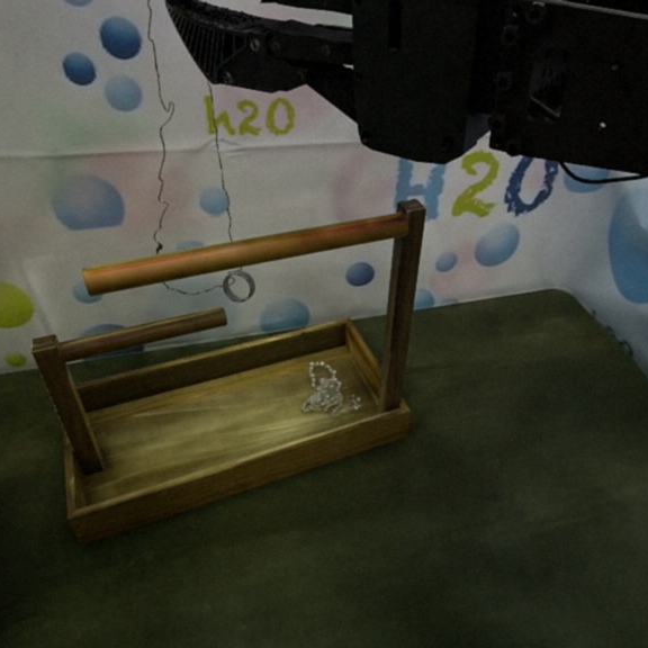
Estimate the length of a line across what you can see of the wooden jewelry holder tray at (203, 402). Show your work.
Actual size ≈ 29.4 cm
Edge pixels: (57, 411), (409, 335)
Size in pixels = √((409 − 57)² + (411 − 335)²) = 360 px
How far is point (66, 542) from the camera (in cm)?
46.7
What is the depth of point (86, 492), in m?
0.499
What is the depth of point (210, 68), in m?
0.264
